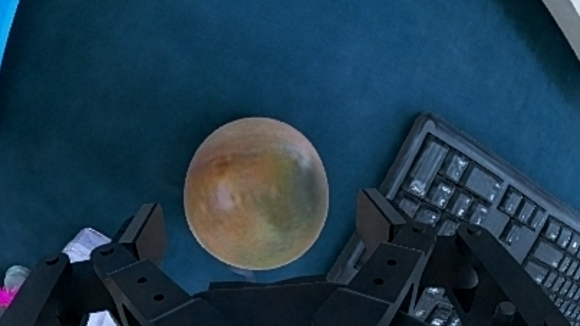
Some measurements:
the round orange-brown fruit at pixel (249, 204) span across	6.8 cm
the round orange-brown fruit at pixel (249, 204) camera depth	14.7 cm
